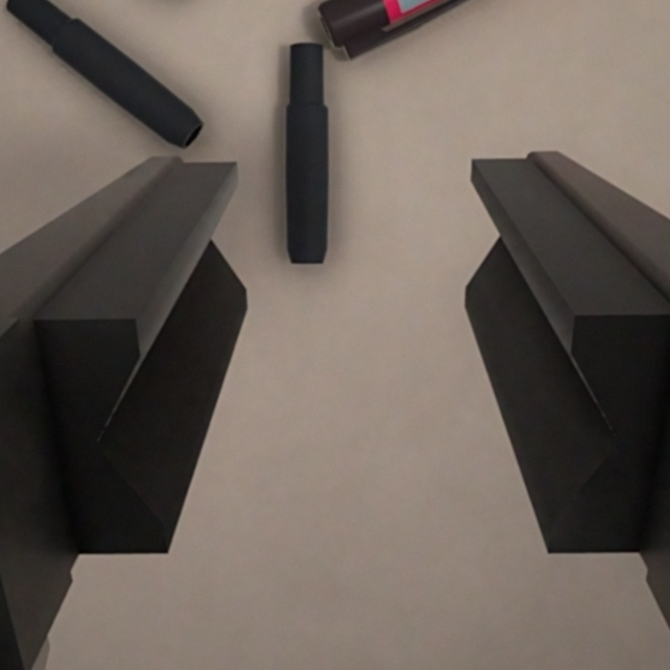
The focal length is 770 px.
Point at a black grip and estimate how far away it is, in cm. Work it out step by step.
Position in the image: (303, 202)
Opposite edges: (306, 42), (306, 263)
Apparent size = 263 - 42 = 221 px
True size ≈ 5.0 cm
Distance = focal length · true size / apparent size = 770 · 5.0 / 221 = 17.4 cm
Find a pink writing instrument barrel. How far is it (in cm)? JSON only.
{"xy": [350, 26], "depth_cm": 17.5}
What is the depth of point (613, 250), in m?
0.07
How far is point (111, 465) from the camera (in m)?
0.06
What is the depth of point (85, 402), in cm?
5.9
